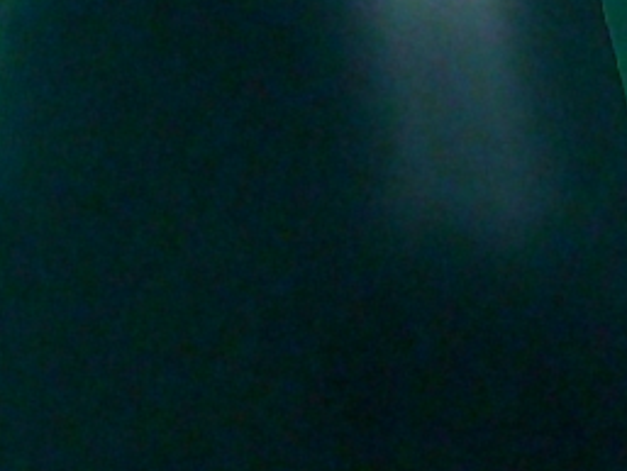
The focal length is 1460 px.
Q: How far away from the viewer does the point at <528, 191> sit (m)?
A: 1.116 meters
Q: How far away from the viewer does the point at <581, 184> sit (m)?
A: 1.135 meters
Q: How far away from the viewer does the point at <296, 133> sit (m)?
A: 1.100 meters
